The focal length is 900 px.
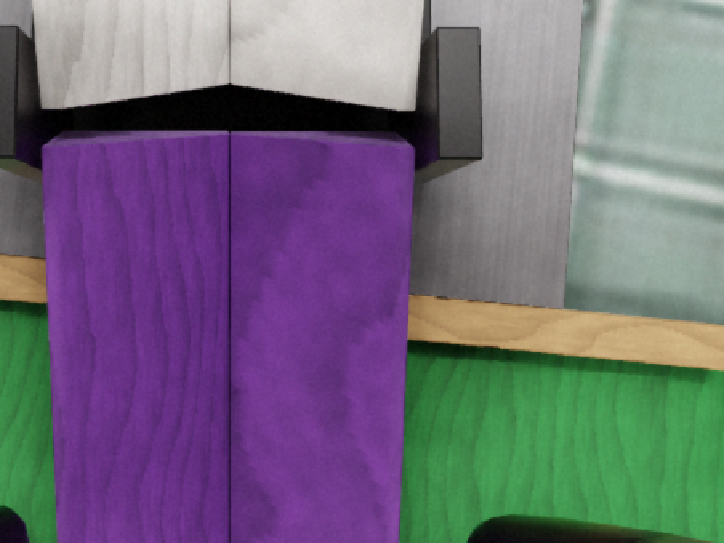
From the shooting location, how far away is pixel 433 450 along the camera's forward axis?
17.4cm

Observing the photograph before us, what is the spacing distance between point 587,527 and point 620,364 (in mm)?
55

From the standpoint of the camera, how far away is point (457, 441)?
0.175 m

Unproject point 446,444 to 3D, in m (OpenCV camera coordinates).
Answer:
(0.015, 0.031, 0.174)

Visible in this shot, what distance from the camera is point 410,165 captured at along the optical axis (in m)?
0.131

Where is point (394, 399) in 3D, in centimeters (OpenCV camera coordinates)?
(0.4, 1.9, 14.1)

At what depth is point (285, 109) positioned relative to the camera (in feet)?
0.517

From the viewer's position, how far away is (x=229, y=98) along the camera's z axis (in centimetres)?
15.6

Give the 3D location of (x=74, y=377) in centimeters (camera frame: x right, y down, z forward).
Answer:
(-4.4, 1.6, 13.5)

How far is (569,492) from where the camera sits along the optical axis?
17.7 cm

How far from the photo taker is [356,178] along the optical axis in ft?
0.438

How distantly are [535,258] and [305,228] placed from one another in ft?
0.164

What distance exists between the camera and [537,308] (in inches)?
6.66

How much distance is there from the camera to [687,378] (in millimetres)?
180
